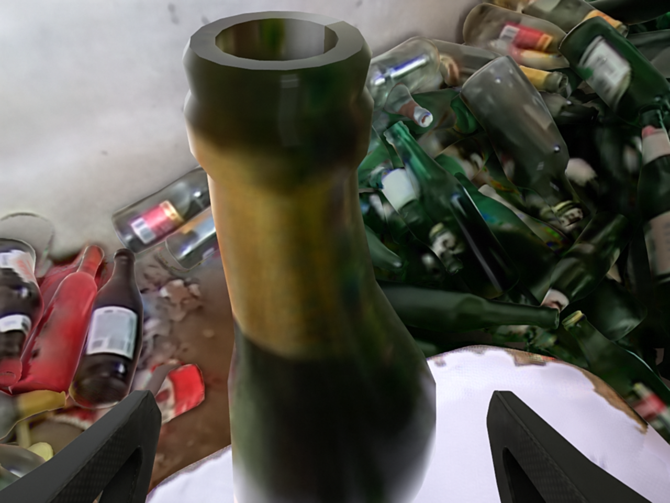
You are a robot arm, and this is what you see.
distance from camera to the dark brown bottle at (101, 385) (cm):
57.1
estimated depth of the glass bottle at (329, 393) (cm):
10.7
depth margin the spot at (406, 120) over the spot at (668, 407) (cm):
25.8
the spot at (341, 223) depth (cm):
8.4
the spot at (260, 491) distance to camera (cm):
13.5
